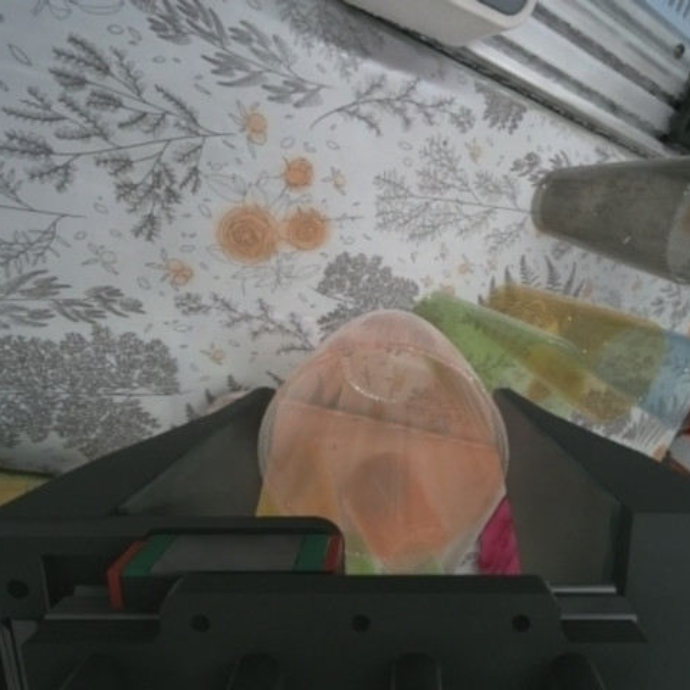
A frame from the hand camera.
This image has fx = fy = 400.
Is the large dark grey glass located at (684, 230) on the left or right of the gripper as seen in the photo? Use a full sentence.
Relative to the gripper, the large dark grey glass located at (684, 230) is on the right.

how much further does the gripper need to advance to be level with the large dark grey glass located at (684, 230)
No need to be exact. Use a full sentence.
The axial distance from the jaws to the large dark grey glass located at (684, 230) is 0.18 metres.

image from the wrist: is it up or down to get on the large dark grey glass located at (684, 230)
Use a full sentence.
As shown by the wrist cam, the gripper reaches the large dark grey glass located at (684, 230) in aim by moving up.

